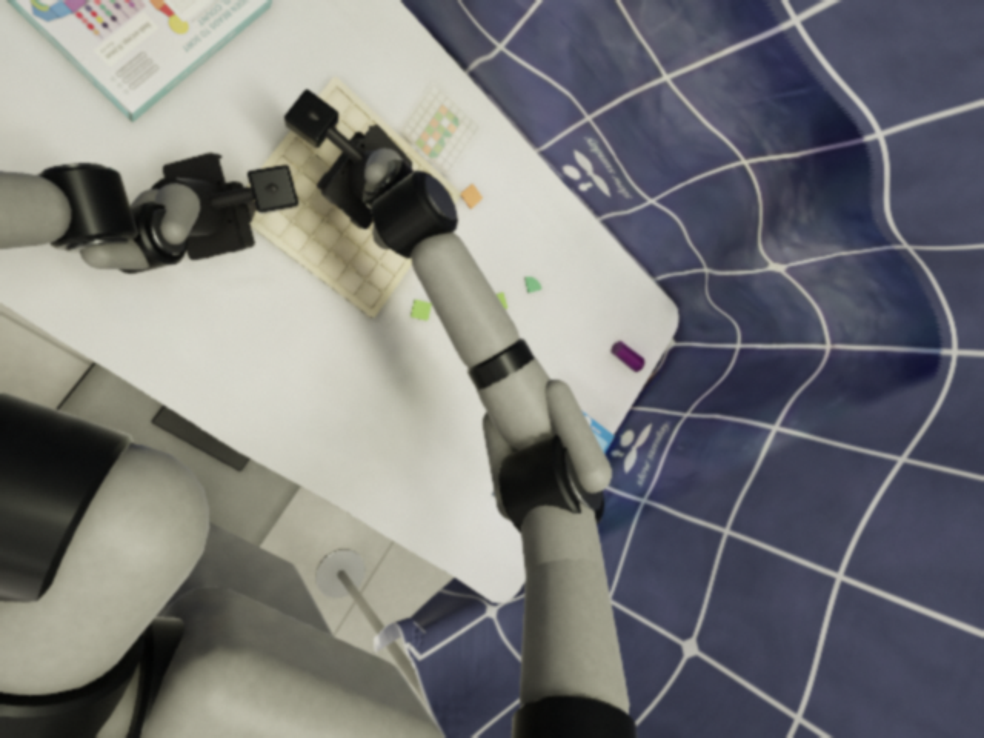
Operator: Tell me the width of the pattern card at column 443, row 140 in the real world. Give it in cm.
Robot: Approximately 9.0 centimeters.
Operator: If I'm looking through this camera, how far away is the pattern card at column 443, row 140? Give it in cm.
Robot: Somewhere near 87.1 centimeters.
